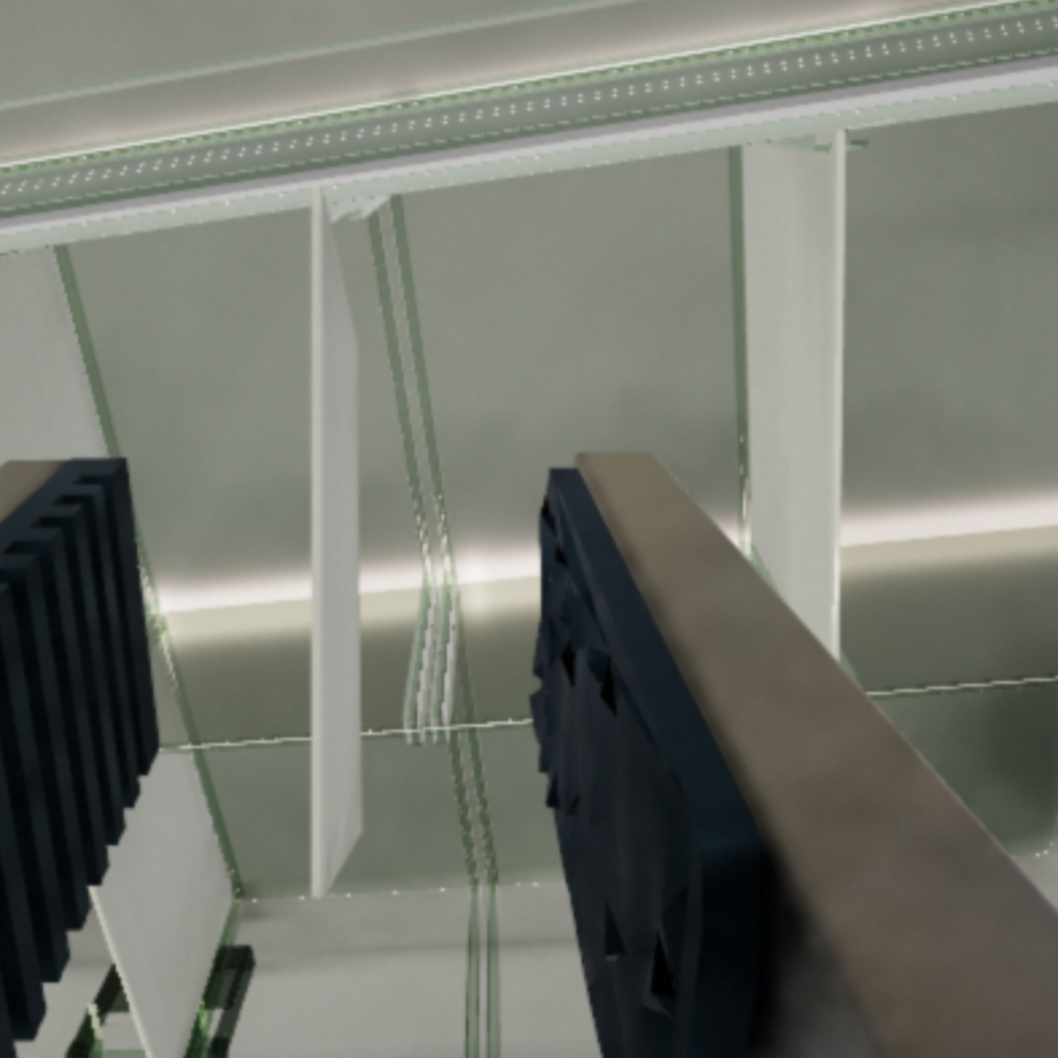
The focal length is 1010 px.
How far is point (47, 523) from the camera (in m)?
0.061
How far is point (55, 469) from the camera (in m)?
0.070
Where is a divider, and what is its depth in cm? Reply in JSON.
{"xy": [332, 843], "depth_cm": 8.8}
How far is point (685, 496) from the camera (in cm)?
6.3
